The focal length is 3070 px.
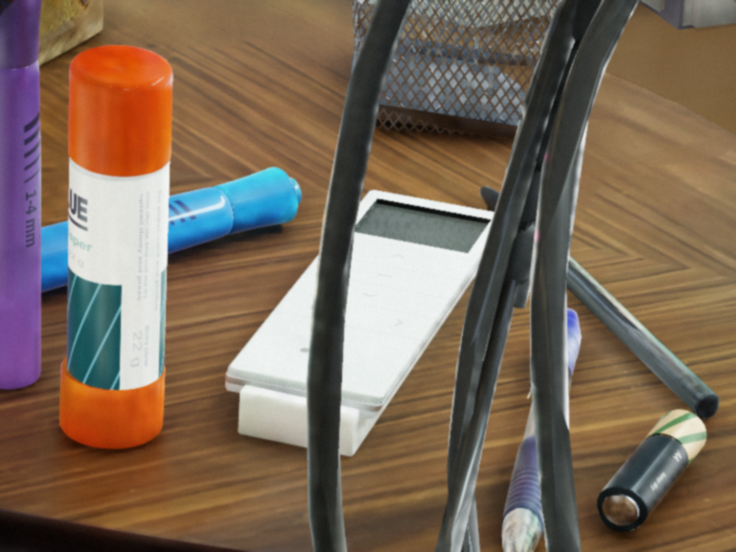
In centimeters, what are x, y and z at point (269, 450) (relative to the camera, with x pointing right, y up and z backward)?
(-2.6, -4.7, -81.8)

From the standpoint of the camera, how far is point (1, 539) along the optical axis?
0.79 m

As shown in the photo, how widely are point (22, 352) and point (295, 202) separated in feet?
0.43

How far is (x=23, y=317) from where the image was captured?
0.83 metres

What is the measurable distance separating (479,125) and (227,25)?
0.418 ft

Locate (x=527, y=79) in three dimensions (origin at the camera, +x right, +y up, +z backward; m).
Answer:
(0.052, 0.064, -1.004)

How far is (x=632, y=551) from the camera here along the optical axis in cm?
78.1

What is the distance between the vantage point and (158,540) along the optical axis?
30.48 inches

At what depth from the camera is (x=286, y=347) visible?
0.84m

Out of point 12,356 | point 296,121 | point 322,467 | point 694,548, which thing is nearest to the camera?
point 322,467

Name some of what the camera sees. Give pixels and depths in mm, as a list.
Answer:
- battery (651, 473): 791 mm
- purple marker (19, 249): 821 mm
- mesh pen holder (459, 93): 1044 mm
- glue stick (125, 226): 784 mm
- thin dark pen (627, 329): 879 mm

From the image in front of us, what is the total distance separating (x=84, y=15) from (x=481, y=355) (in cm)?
48.7

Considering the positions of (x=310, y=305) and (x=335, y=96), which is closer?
(x=310, y=305)

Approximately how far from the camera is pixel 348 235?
415 mm

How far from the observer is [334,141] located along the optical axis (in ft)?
3.31

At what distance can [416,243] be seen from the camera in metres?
0.90

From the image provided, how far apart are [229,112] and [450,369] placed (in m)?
0.19

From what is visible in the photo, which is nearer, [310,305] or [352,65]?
[310,305]
